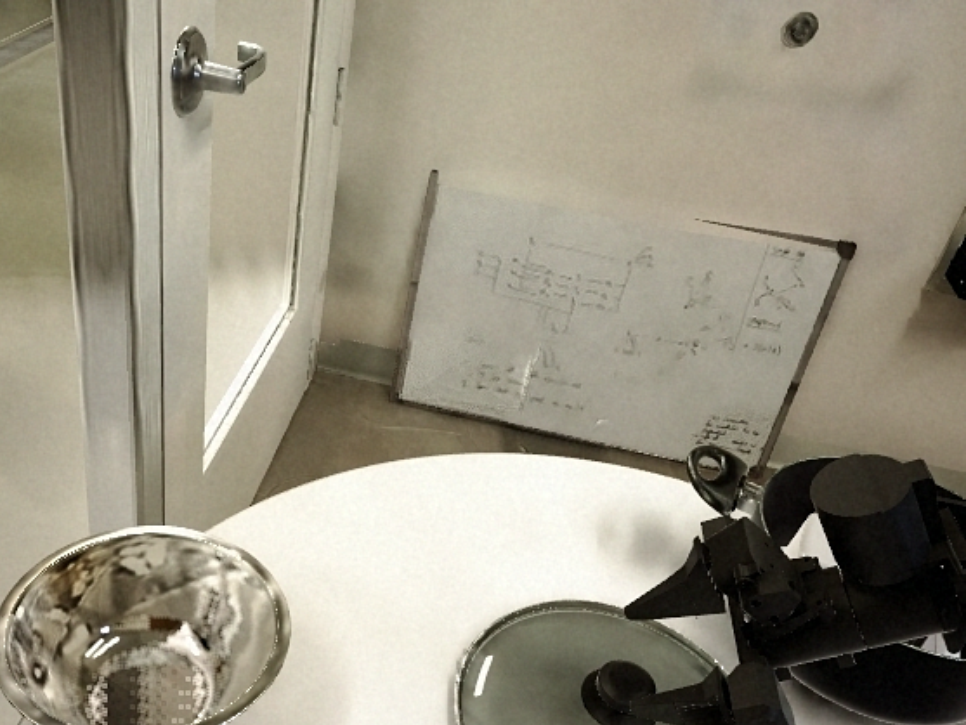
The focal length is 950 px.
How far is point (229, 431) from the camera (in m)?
1.619
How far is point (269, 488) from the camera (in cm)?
200.2
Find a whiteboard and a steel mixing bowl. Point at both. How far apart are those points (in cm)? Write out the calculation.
Whiteboard: pixel (656, 297), depth ≈ 210.8 cm
Steel mixing bowl: pixel (153, 595), depth ≈ 74.8 cm
Gap in the image plane ≈ 84.8 cm
Depth gap = 210.8 − 74.8 = 136.0 cm
Distance = √(gap in the image plane² + depth gap²) = √(84.8² + 136.0²) = 160.3 cm
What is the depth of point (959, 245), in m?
1.951
